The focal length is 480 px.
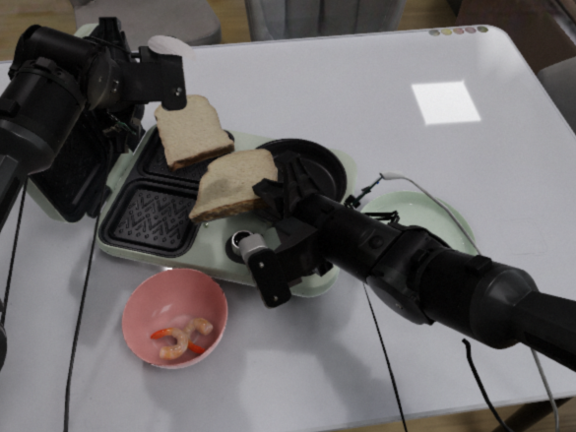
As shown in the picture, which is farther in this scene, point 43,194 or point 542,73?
point 542,73

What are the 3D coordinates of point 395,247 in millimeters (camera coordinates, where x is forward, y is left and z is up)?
(400, -90, -26)

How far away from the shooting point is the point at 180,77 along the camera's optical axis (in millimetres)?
533

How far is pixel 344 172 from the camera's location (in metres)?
0.711

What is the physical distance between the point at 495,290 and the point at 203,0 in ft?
5.212

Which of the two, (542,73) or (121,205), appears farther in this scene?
(542,73)

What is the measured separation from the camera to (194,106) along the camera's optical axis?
789 mm

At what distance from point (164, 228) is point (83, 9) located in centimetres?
125.4

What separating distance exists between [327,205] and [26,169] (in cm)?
26.0

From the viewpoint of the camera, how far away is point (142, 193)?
2.364 ft

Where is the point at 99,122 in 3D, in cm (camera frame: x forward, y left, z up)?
(56.3, 22.1, 11.0)

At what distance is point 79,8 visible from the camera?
62.78 inches

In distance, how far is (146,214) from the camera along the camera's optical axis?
2.292 ft

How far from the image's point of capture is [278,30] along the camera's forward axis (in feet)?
4.721

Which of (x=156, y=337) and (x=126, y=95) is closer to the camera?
(x=126, y=95)

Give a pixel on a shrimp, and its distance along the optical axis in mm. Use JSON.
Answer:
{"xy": [180, 336], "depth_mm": 616}

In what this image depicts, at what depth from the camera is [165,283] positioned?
649 millimetres

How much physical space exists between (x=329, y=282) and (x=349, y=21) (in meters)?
1.069
